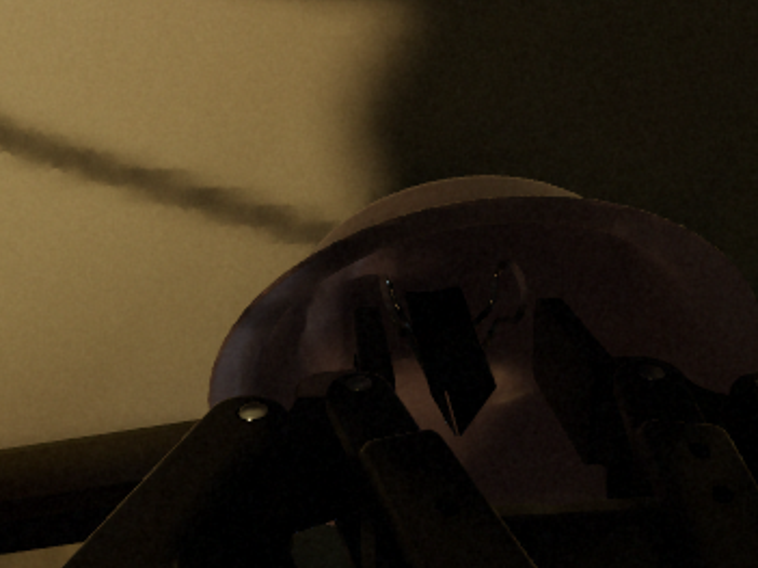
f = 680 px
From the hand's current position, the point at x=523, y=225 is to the right.
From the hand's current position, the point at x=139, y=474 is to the left.
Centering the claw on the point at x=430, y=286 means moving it 4 millimetres left and 7 millimetres up.
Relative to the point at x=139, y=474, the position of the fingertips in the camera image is higher.
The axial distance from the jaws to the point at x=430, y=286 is 15 millimetres.
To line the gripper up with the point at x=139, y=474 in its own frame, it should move 96 millimetres left and 72 millimetres down.
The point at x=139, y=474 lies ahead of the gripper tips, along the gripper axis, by 50 millimetres.
